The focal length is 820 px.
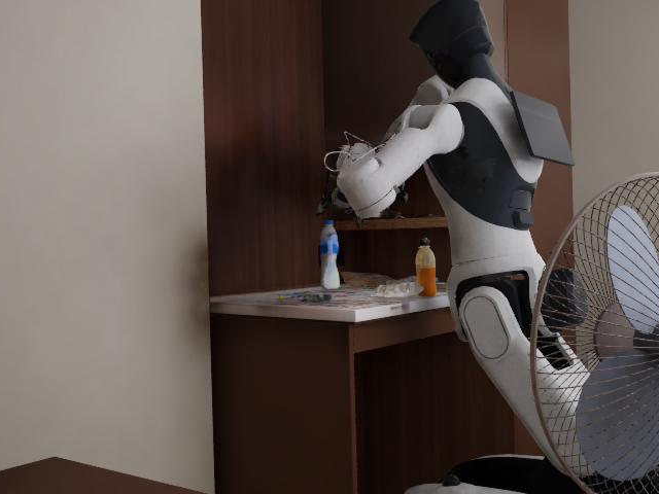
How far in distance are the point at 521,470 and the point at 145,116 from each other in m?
1.412

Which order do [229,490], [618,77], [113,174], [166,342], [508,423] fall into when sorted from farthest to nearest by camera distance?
[618,77] > [508,423] > [229,490] > [166,342] > [113,174]

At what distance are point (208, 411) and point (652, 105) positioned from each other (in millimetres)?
2355

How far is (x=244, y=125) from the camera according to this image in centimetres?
263.7

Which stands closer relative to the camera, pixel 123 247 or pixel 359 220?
pixel 123 247

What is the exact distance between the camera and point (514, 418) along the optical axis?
278.2 centimetres

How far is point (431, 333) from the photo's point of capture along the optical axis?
242.7 cm

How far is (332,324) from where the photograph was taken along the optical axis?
2122mm

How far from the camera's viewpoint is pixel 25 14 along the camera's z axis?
6.170ft

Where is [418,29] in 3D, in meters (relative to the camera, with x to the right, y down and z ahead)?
(0.242, -0.591, 2.248)

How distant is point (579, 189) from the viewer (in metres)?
3.744

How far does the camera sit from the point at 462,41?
7.132ft

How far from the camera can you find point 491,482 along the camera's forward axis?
2.356m

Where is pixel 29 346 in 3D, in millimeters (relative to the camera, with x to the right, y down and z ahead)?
(-691, 229, 1877)

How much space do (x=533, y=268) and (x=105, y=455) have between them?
3.828 feet

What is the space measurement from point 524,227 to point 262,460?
0.951 m

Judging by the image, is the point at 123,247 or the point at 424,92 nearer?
the point at 123,247
